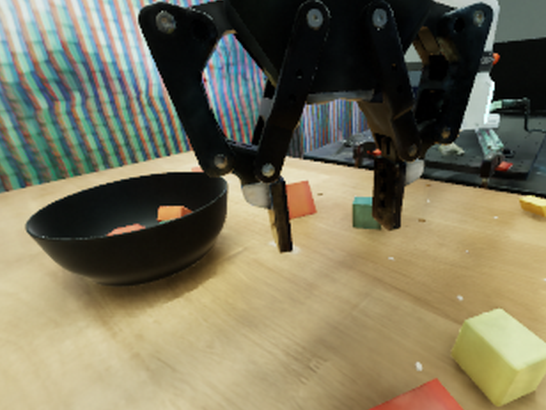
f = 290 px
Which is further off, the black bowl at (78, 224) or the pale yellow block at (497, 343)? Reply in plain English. Looking at the black bowl at (78, 224) and the pale yellow block at (497, 343), the one further back is the black bowl.
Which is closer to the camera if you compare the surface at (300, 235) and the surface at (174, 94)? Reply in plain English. Between the surface at (300, 235) and the surface at (174, 94), the one closer to the camera is the surface at (174, 94).
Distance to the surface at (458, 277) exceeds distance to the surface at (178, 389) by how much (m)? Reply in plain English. The surface at (458, 277) is farther from the camera than the surface at (178, 389) by 0.050 m.
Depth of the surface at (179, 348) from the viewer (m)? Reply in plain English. The estimated depth of the surface at (179, 348) from the camera is 0.205 m.
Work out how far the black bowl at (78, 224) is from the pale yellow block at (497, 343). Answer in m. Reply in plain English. Between the black bowl at (78, 224) and the pale yellow block at (497, 343), the distance is 0.379 m.
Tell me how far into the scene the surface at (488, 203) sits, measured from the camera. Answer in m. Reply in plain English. The distance between the camera and the surface at (488, 203) comes out to 0.347 m.
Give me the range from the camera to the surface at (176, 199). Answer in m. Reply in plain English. The surface at (176, 199) lies at roughly 0.388 m from the camera.
